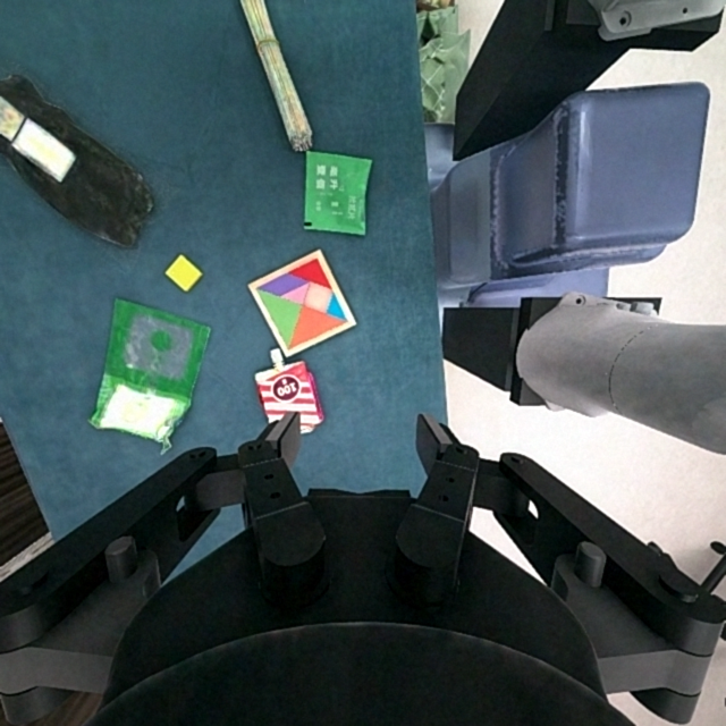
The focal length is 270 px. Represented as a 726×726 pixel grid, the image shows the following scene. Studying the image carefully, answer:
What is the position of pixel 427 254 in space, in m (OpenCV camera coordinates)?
(0.096, -0.162, 0.411)

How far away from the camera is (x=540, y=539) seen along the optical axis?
81mm

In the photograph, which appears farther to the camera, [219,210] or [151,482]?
[219,210]

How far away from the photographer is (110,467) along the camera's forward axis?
1.484 ft

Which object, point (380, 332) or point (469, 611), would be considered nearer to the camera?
point (469, 611)

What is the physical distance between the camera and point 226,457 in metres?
0.106

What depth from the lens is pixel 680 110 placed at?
1.186 ft

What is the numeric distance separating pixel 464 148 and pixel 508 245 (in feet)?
0.983

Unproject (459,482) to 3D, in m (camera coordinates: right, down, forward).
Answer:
(0.028, 0.034, 0.078)

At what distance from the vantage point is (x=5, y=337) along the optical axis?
1.323 ft

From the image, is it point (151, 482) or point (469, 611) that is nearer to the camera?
point (469, 611)

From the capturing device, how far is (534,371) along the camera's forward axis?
401mm

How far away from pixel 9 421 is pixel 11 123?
413 mm

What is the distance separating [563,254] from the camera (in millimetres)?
418

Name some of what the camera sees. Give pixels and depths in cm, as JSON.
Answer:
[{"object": "red striped pouch", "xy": [287, 389], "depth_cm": 41.2}, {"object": "wooden tangram board", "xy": [320, 296], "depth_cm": 41.2}, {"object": "black bag", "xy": [78, 194], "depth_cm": 34.7}, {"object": "green flat sachet", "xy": [331, 209], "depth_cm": 38.4}]

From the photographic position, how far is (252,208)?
15.20 inches

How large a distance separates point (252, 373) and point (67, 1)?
0.501 metres
